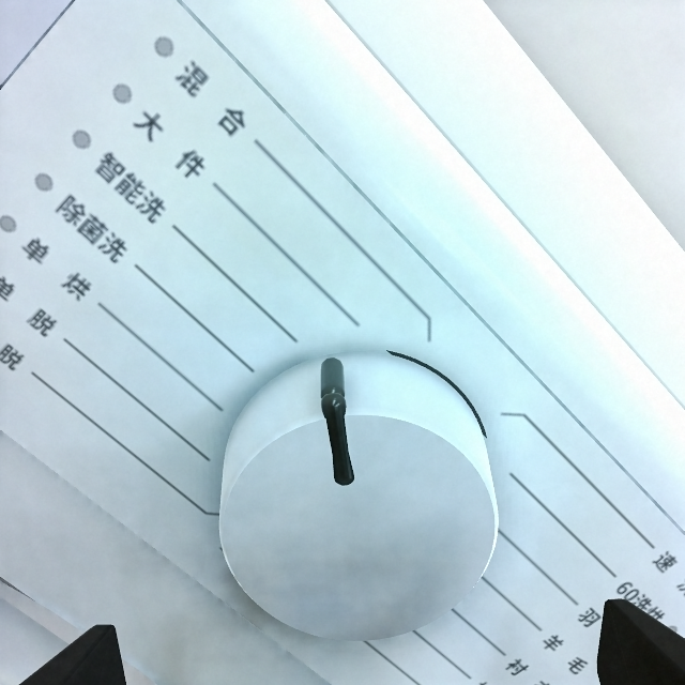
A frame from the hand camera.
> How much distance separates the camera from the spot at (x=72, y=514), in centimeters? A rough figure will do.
16 cm
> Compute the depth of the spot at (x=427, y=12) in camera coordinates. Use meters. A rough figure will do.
0.24 m
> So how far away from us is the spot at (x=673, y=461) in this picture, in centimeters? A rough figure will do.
15 cm
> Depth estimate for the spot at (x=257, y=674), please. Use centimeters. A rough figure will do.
17 cm
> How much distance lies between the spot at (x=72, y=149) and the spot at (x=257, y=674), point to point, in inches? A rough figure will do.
5 in
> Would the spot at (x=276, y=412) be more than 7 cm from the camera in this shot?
Yes
